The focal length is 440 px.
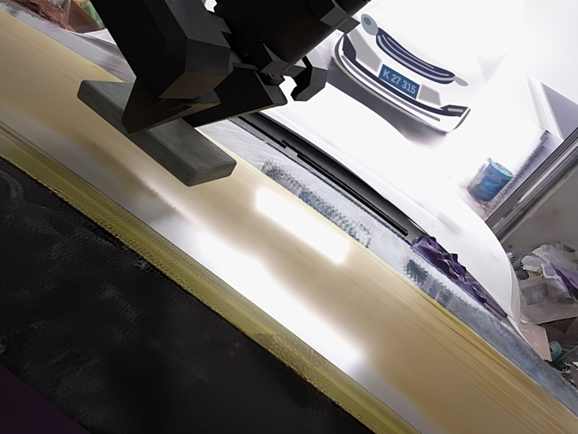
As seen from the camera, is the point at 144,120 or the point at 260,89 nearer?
the point at 144,120

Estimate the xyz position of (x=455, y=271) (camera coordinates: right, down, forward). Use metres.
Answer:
(0.410, 0.134, 1.089)

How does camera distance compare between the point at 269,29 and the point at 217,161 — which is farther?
the point at 217,161

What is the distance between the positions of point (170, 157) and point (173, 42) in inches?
4.15

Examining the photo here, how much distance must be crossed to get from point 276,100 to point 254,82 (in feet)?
0.063

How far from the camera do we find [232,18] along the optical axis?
23.2 cm

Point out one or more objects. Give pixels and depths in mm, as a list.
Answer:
- grey sanding block (198,160): 281 mm

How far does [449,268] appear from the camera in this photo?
0.982 meters

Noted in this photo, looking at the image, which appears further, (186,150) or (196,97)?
(186,150)

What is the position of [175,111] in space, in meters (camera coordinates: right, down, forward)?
(-0.062, -0.057, 0.241)

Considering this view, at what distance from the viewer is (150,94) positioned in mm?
253

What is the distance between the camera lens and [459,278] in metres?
0.982

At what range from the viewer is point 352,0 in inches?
8.82

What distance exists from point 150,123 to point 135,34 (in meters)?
0.084

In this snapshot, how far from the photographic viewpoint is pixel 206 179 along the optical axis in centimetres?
28.8

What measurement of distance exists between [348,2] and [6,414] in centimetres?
22.9

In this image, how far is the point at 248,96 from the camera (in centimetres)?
30.7

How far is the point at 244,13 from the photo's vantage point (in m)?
0.229
